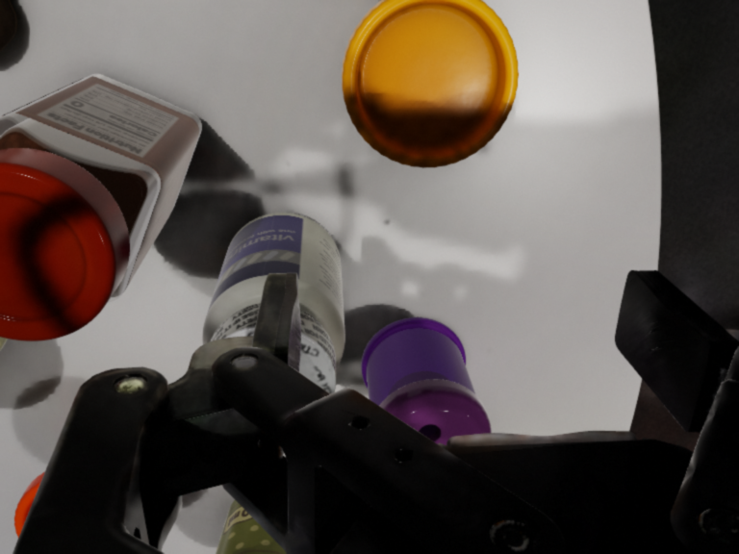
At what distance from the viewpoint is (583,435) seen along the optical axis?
0.346 ft

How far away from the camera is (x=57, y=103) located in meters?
0.188

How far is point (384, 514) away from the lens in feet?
0.281

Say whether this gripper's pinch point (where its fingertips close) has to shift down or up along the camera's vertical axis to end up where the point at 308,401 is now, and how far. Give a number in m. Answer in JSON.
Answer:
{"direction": "down", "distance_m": 0.018}

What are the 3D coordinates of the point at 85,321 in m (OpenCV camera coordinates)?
(-0.067, 0.011, 0.158)

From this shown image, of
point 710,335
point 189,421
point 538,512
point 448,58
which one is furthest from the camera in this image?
point 448,58

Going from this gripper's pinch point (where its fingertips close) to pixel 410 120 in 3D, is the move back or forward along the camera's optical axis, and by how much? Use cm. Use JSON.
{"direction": "forward", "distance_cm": 2.5}

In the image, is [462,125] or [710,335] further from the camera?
[462,125]

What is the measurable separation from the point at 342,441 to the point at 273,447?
1.31 inches

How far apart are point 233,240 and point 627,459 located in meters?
0.188

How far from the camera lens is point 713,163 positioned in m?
1.039

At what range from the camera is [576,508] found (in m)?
0.089

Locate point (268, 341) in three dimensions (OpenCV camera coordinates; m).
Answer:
(-0.019, 0.012, 0.128)

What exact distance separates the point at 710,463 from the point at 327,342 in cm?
12.5

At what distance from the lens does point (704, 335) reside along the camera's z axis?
0.134m

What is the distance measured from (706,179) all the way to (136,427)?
112.1 cm

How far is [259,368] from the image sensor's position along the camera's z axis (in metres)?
0.114

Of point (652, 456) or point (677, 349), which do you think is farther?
point (677, 349)

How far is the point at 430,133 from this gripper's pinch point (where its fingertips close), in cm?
5.4

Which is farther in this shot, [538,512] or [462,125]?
[462,125]

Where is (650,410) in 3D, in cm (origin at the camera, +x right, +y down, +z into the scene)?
(52.5, 24.9, 124.1)

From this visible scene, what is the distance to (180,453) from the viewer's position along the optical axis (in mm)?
114

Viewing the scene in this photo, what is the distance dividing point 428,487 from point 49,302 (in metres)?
0.111

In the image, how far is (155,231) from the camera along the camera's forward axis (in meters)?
0.213

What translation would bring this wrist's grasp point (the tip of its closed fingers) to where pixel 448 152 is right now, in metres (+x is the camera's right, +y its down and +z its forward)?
(0.001, -0.040, 0.023)

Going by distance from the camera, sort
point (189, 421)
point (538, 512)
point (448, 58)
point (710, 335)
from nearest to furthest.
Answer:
point (538, 512)
point (189, 421)
point (710, 335)
point (448, 58)

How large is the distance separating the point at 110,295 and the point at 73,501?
7.9 centimetres
